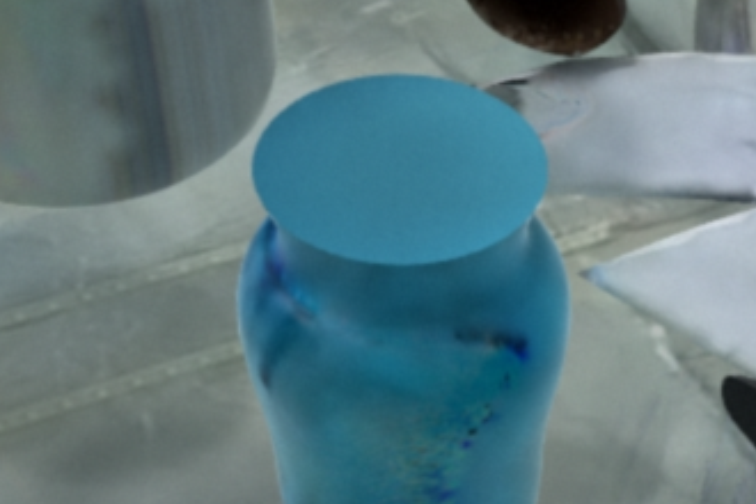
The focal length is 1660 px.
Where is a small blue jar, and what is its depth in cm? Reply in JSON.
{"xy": [360, 395], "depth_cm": 25.2}
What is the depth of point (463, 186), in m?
0.248
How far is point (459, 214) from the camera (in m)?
0.244
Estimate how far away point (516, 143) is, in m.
0.255
